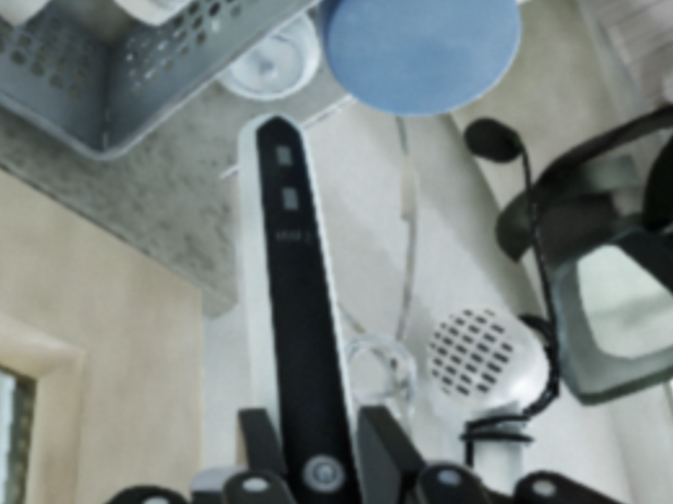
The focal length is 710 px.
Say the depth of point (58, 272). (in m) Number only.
0.220
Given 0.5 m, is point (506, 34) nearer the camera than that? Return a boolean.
True
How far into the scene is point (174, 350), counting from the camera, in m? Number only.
0.255
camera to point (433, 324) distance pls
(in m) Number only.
0.581
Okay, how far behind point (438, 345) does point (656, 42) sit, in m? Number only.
0.951
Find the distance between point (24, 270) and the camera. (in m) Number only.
0.207
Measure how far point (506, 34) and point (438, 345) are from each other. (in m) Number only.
0.287
